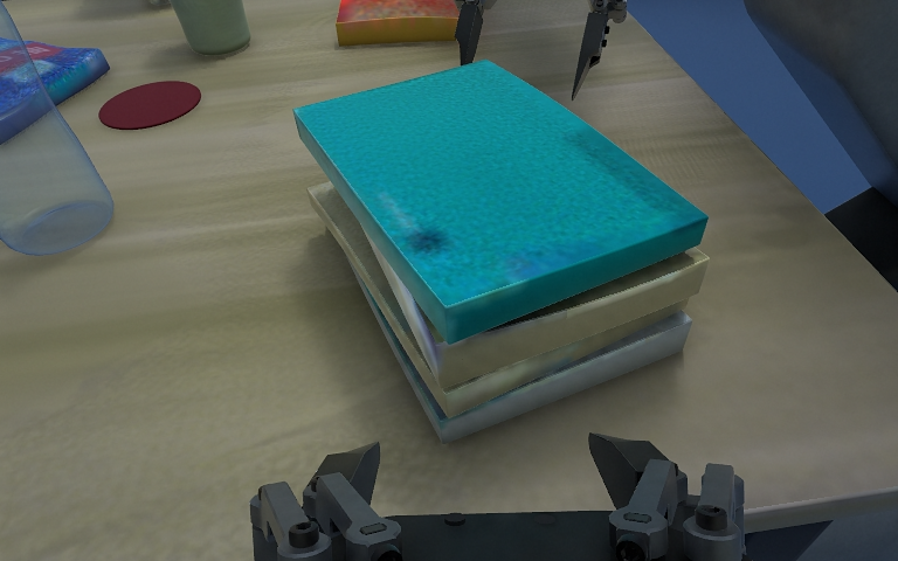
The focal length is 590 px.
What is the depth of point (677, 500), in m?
0.150
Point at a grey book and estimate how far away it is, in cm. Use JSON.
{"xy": [670, 334], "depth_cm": 29.9}
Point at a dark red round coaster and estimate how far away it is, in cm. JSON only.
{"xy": [177, 97], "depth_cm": 55.9}
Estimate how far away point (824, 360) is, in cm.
30.6
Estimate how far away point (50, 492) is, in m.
0.277
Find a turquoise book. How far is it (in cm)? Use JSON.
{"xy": [461, 226], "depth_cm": 25.7}
